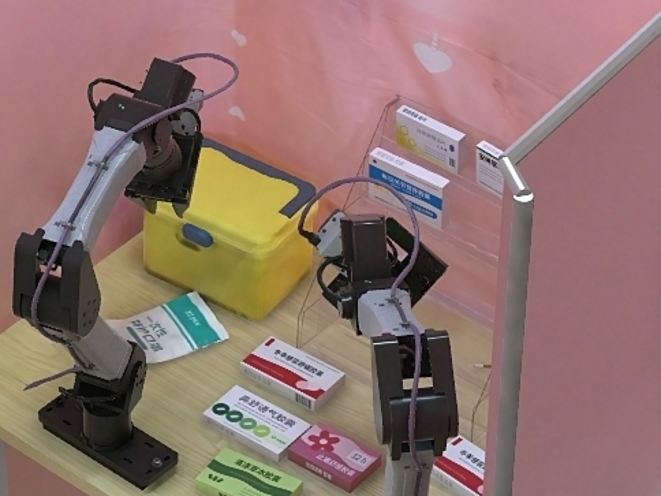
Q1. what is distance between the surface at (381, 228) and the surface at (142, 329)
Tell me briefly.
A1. Best guess: 0.56m.

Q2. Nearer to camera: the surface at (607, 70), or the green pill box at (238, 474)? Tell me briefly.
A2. The surface at (607, 70) is closer to the camera.

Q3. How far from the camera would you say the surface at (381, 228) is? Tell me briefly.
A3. Somewhere near 4.21m.

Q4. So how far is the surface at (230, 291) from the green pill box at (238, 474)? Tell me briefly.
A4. I'd say 0.35m.

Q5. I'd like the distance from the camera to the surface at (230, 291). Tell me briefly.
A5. It's about 4.67m away.

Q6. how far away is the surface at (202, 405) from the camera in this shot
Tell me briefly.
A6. Somewhere near 4.55m.

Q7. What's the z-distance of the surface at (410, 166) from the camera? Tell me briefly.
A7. It's roughly 4.50m from the lens.

